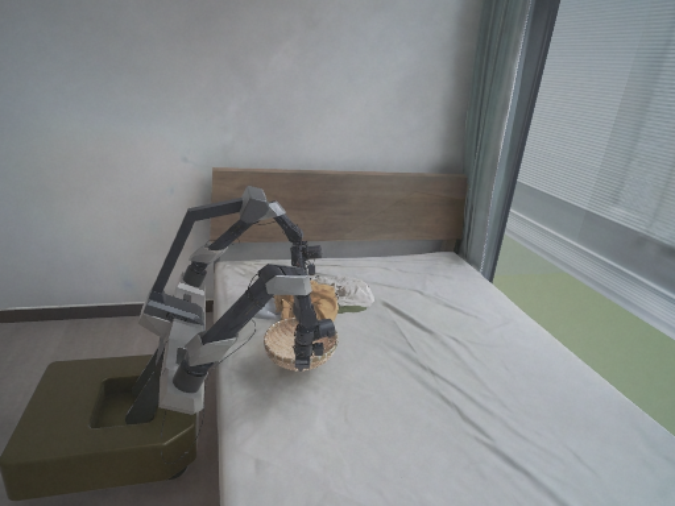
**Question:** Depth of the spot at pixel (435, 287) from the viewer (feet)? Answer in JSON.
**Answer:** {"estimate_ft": 7.9}

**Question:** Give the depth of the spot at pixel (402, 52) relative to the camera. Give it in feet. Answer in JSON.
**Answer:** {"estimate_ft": 8.0}

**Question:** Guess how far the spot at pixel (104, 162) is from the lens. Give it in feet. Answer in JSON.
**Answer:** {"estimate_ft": 7.5}

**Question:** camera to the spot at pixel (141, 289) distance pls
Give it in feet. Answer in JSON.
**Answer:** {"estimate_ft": 8.6}

